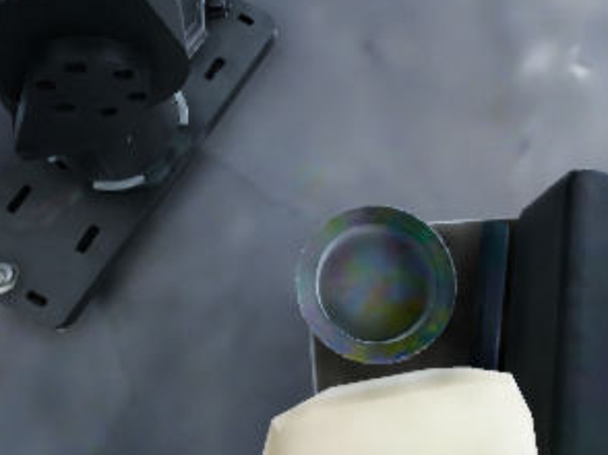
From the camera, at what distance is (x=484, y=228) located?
0.496 ft

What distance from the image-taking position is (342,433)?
2.78 inches

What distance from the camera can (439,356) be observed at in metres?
0.15

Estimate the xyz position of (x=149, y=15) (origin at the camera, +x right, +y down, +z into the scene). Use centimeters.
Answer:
(-4.4, -6.1, 16.4)

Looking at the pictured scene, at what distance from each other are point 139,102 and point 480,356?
5.42 inches

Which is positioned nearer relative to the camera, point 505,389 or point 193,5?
point 505,389

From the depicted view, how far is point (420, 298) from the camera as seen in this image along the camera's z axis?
0.15 meters

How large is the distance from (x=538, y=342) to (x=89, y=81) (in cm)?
15.0

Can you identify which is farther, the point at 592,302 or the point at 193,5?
the point at 193,5

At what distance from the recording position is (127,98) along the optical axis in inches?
7.43

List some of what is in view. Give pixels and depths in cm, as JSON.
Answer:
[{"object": "round grey container", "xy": [371, 267], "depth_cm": 15.1}]

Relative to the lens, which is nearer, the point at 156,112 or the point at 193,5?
the point at 156,112

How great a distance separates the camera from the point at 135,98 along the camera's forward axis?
0.19 m

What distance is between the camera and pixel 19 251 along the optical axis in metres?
0.28

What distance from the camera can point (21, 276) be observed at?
0.27 m

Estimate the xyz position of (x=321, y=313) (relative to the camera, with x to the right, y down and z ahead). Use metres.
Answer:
(0.005, 0.022, 0.137)

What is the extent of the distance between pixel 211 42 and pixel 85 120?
5.04 inches

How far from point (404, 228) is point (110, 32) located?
10.4 centimetres
